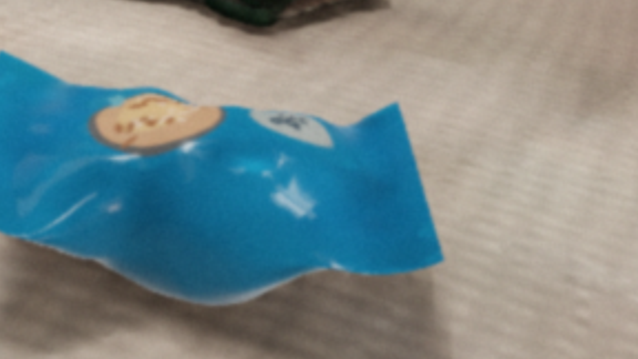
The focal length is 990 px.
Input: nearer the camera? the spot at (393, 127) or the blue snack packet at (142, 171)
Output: blue snack packet at (142, 171)
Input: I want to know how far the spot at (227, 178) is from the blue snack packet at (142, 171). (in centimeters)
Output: 1.6
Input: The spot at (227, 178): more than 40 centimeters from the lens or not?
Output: No.
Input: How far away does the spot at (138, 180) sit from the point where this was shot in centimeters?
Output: 17.7
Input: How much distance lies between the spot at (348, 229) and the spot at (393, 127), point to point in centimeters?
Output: 4.6
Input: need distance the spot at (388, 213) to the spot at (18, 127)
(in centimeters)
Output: 7.3
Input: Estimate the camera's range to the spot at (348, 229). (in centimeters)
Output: 17.8
